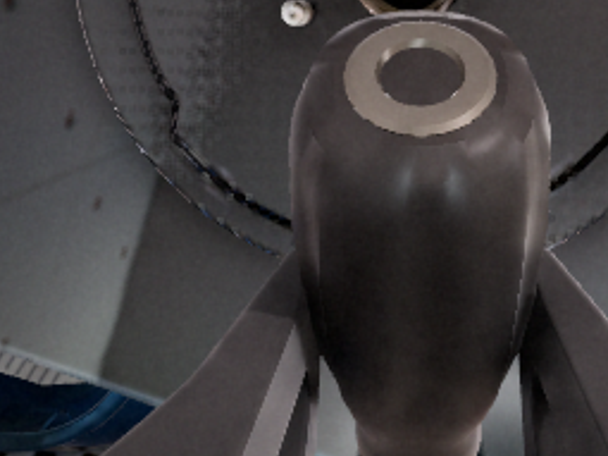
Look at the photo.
Give me the range from the camera to the spot at (504, 407). (Unit: millimetres) Use a full sentence.
=> Measured from the camera, the spot at (504, 407) is 255 millimeters away.
Figure out whether the spot at (261, 177) or the spot at (373, 70) is nearer the camera. Use a full sentence.
=> Between the spot at (373, 70) and the spot at (261, 177), the one more in the foreground is the spot at (373, 70).
Please give distance of the spot at (373, 70) from the spot at (504, 407). (Unit: millimetres) Use a full sentence.
=> The spot at (373, 70) and the spot at (504, 407) sit about 191 millimeters from each other.
please estimate depth for the spot at (120, 70)
(Unit: millimetres) Use a full sentence.
=> By my estimate, the spot at (120, 70) is 243 millimeters from the camera.
Work out which of the spot at (380, 70) and the spot at (315, 5) is closer to the camera. Use a full sentence.
=> Between the spot at (380, 70) and the spot at (315, 5), the one closer to the camera is the spot at (380, 70).
